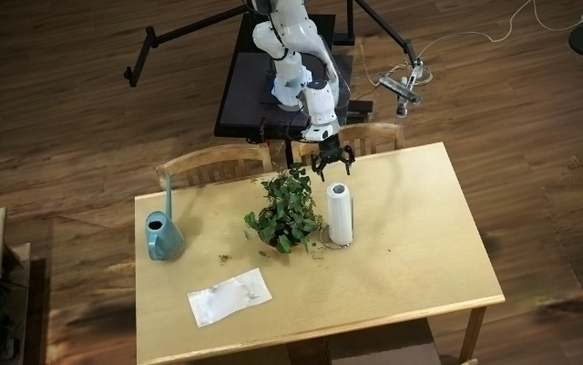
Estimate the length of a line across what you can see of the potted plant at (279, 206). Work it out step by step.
True span ≈ 27.3 cm
Endpoints: (270, 181), (295, 250)
Apparent span = √((295 - 270)² + (250 - 181)²) = 73 px
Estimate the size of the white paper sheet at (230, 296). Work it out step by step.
True span ≈ 27.9 cm
Endpoints: (192, 311), (265, 284)
Apparent span = √((265 - 192)² + (311 - 284)²) = 78 px
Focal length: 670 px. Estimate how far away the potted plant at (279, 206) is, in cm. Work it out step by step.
Distance from the camera = focal length · true span / apparent span = 670 · 27.3 / 73 = 250.6 cm
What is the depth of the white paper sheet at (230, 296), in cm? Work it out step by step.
Distance from the camera = focal length · true span / apparent span = 670 · 27.9 / 78 = 239.7 cm
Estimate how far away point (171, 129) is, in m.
4.03
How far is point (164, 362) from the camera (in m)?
2.33
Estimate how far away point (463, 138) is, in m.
3.79
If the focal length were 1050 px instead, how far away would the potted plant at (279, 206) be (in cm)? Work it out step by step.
Distance from the camera = focal length · true span / apparent span = 1050 · 27.3 / 73 = 392.7 cm
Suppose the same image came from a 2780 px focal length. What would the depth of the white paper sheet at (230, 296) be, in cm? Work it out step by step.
Distance from the camera = focal length · true span / apparent span = 2780 · 27.9 / 78 = 994.4 cm
